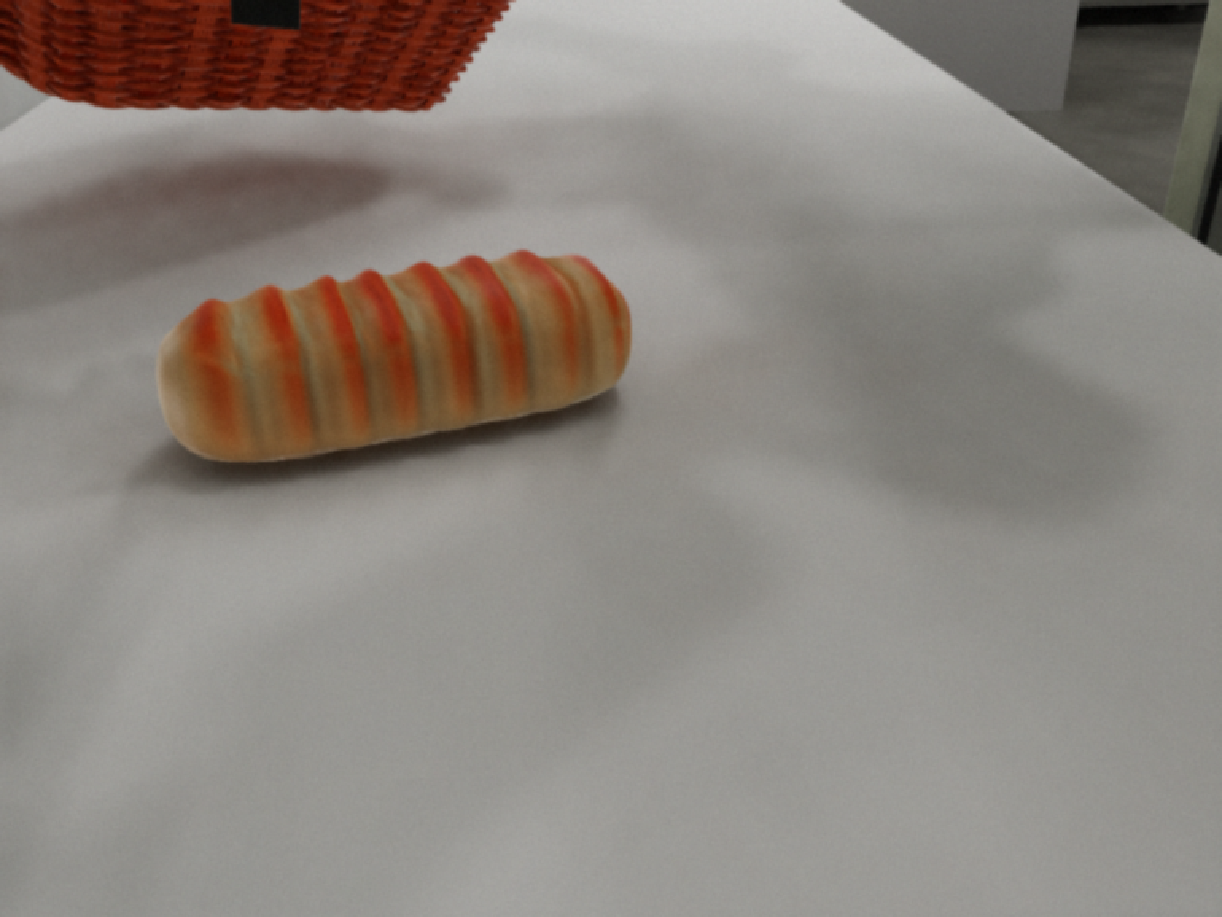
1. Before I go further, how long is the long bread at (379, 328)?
About 139 mm
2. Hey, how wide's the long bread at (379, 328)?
About 51 mm
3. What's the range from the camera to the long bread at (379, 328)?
About 347 mm
